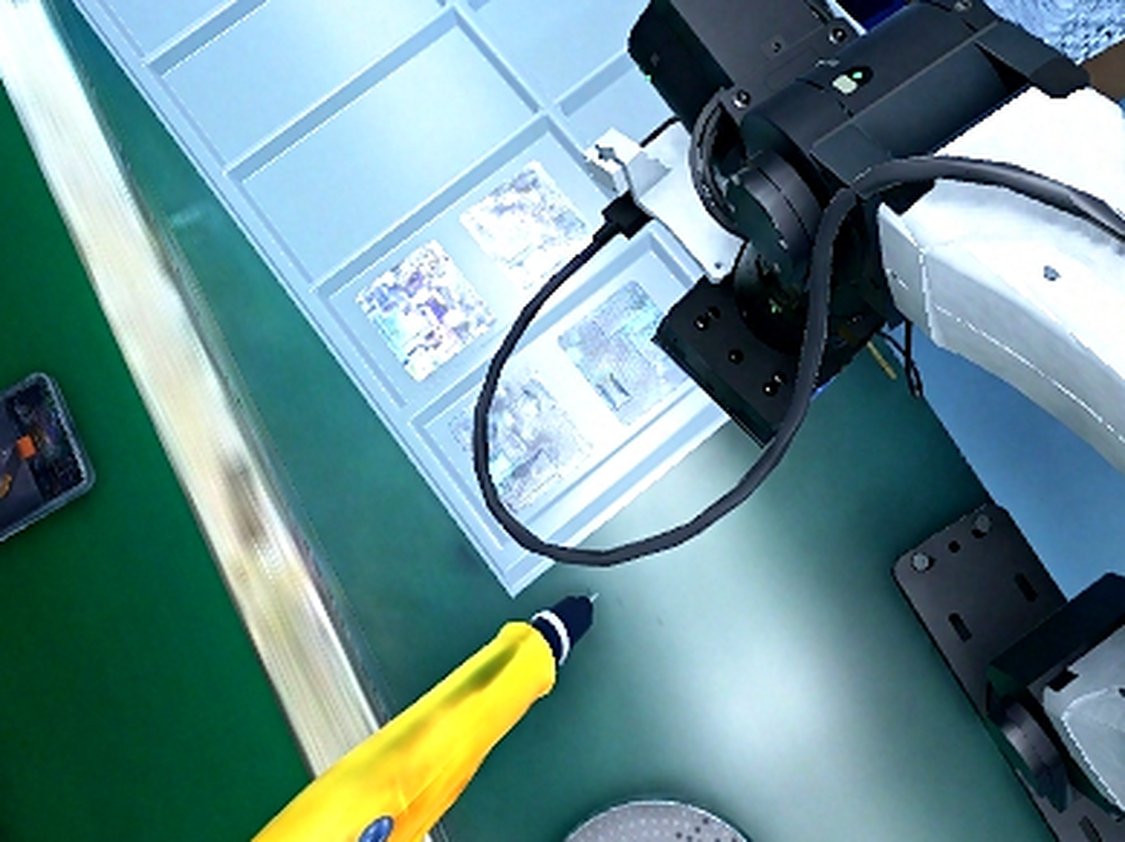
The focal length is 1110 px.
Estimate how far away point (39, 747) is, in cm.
60.6
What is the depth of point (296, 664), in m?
0.599
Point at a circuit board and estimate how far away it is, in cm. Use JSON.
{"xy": [530, 247], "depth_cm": 65.6}
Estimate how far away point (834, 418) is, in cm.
62.3
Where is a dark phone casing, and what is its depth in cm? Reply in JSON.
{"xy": [24, 449], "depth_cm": 64.6}
